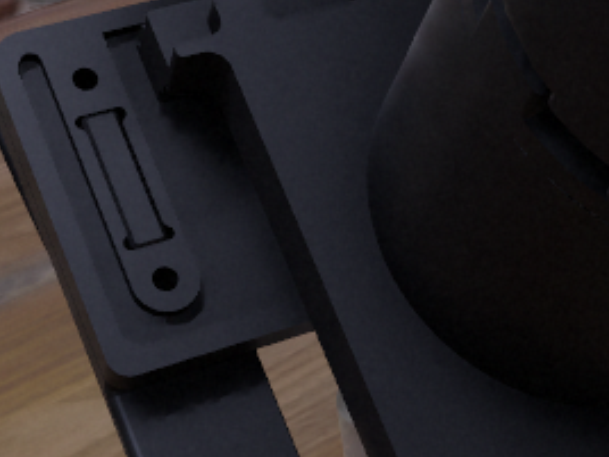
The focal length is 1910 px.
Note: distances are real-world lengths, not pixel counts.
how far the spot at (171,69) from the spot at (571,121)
~76 mm

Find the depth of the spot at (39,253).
Around 605 mm.

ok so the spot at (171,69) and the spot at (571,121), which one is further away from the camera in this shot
The spot at (171,69) is the more distant one.

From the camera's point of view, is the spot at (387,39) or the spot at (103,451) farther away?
I think the spot at (103,451).

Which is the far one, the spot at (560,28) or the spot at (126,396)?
That would be the spot at (126,396).

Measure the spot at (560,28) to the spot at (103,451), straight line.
Roughly 316 mm.

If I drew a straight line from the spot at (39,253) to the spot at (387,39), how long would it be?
About 369 mm apart.

